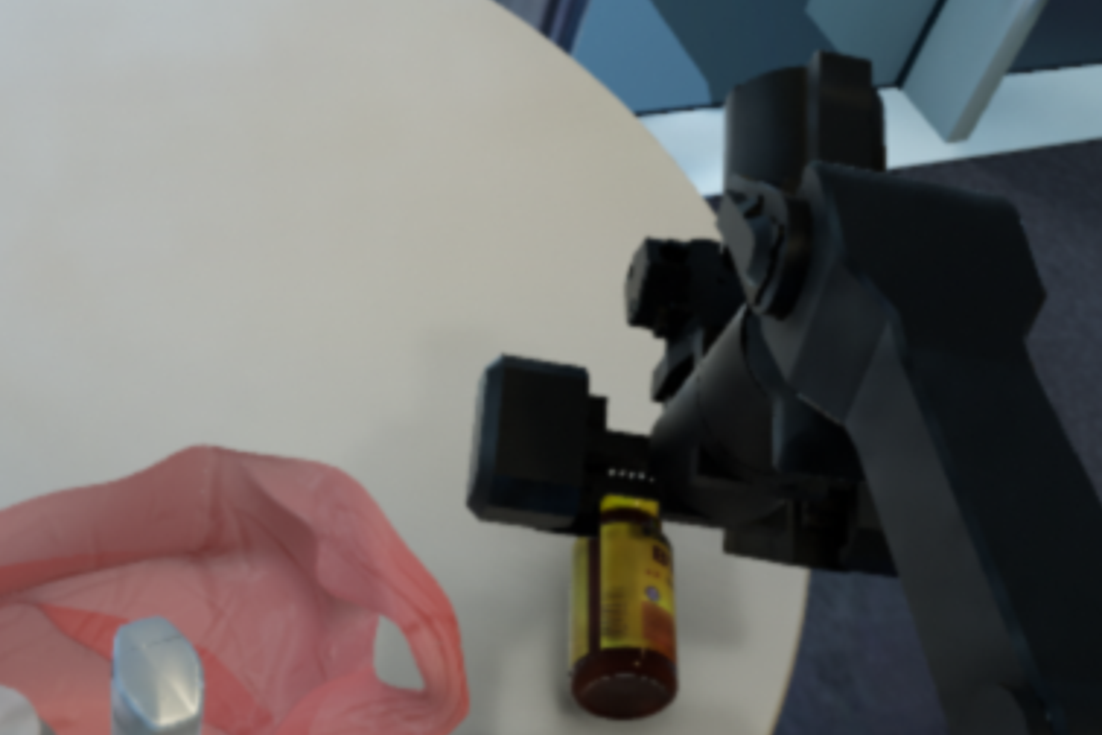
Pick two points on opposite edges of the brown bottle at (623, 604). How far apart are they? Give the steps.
Actual span ≈ 10.2 cm
Endpoints: (623, 507), (623, 720)
Span in pixels = 720 - 507 = 213 px
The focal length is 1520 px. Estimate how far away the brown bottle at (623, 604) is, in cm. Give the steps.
Distance = focal length * actual span / span in pixels = 1520 * 10.2 / 213 = 72.8 cm
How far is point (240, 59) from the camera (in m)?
0.94
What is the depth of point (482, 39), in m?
1.02
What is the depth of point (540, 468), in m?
0.56
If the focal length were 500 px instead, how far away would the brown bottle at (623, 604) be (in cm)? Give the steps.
Distance = focal length * actual span / span in pixels = 500 * 10.2 / 213 = 23.9 cm
